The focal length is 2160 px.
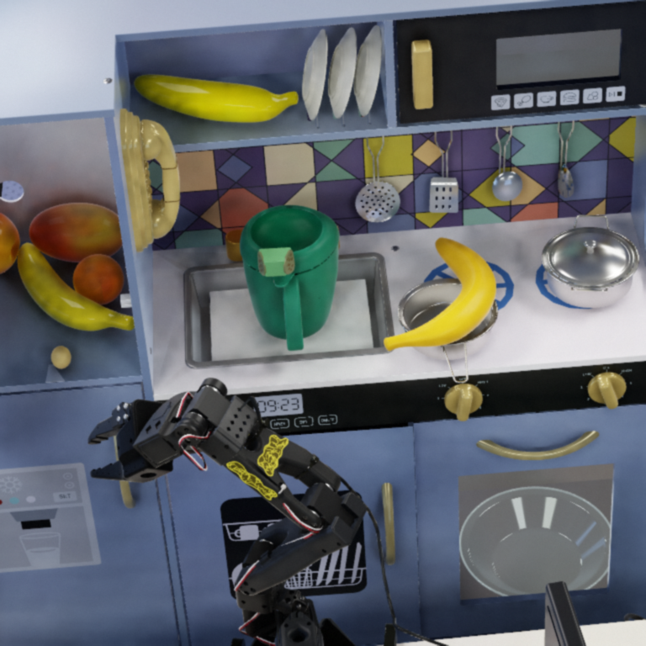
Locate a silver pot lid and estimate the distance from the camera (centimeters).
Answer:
[608,264], 220.1 centimeters

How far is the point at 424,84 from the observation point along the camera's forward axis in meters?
2.046

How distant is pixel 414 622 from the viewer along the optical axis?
2397mm

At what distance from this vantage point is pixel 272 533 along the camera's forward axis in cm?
199.9

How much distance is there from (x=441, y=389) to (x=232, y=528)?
11.24 inches

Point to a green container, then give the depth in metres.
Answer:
[295,312], 2.132 metres

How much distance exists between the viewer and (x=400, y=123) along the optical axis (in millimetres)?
2097

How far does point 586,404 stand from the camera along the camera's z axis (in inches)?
86.47

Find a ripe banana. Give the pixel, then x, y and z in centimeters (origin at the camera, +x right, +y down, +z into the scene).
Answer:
(475, 273), at (15.3, -4.9, 216.3)

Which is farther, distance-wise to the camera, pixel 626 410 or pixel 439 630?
pixel 439 630

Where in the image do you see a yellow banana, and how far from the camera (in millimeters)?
(226, 99), 2092 millimeters

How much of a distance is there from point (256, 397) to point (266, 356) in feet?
0.177

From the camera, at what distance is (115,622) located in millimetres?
2369

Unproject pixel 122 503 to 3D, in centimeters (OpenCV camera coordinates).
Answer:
(-20.9, 18.8, 224.8)

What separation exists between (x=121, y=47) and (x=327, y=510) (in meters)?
0.514

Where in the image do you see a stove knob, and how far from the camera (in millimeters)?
[609,382], 2159 millimeters

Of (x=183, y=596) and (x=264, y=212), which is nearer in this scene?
(x=264, y=212)

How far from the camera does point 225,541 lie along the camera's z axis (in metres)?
2.295

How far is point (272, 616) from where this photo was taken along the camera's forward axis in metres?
2.051

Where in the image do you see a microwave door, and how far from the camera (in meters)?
(594, 39), 2.057 meters

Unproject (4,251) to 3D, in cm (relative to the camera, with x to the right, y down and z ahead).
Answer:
(-32.7, -7.3, 221.9)

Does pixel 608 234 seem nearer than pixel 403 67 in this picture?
No

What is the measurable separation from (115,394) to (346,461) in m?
0.254
